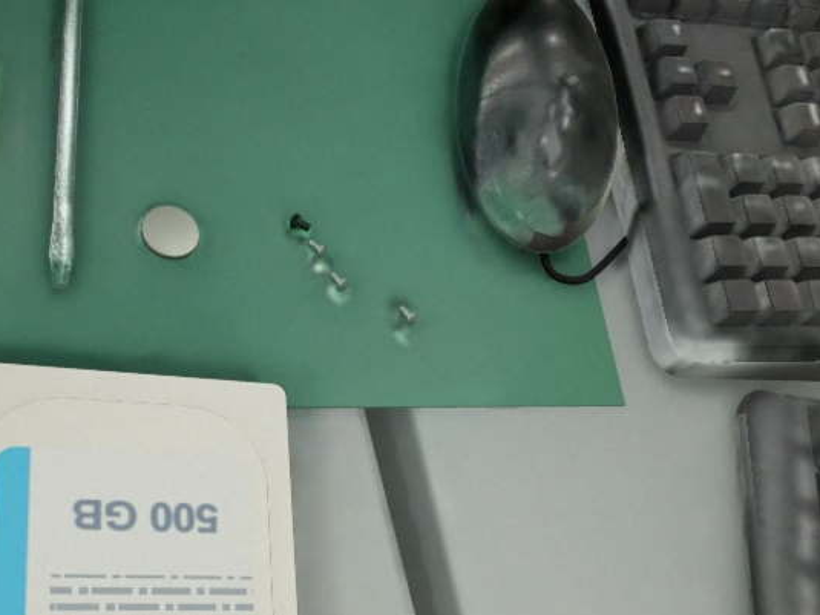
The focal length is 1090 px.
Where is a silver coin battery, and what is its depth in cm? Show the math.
Position in the image: (160, 238)
Opposite edges: (141, 233), (198, 233)
Span in the image = 198 - 141 = 57 px
Physical span: about 2.0 cm
Distance from the camera = focal length * physical span / span in the image = 1090 * 2.0 / 57 = 38.2 cm
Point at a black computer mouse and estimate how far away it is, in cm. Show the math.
Position in the image: (546, 189)
Opposite edges: (458, 147), (617, 136)
Span in the image = sqrt((617 - 458)^2 + (147 - 136)^2) = 159 px
Physical span: about 6.4 cm
Distance from the camera = focal length * physical span / span in the image = 1090 * 6.4 / 159 = 43.9 cm
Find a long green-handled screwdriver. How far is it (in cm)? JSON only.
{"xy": [62, 213], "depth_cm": 35.1}
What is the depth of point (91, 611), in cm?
29.4
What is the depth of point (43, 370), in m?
0.314
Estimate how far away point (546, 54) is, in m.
0.420
